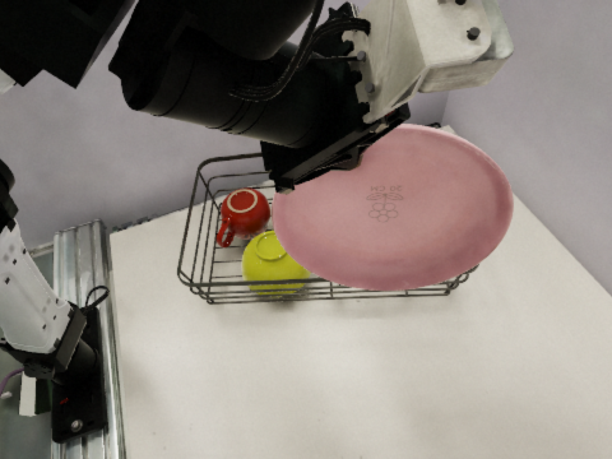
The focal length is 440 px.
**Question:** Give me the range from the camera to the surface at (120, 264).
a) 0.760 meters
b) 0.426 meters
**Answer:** a

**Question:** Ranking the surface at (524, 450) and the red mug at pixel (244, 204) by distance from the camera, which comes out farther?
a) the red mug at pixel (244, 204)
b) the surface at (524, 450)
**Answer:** a

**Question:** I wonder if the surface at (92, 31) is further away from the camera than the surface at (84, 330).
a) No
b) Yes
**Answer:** a

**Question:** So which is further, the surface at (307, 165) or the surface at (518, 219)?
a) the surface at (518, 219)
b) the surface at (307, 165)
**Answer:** a

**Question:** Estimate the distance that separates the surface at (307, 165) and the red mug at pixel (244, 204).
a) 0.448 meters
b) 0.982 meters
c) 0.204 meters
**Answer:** a

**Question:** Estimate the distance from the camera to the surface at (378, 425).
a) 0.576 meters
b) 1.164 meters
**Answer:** a

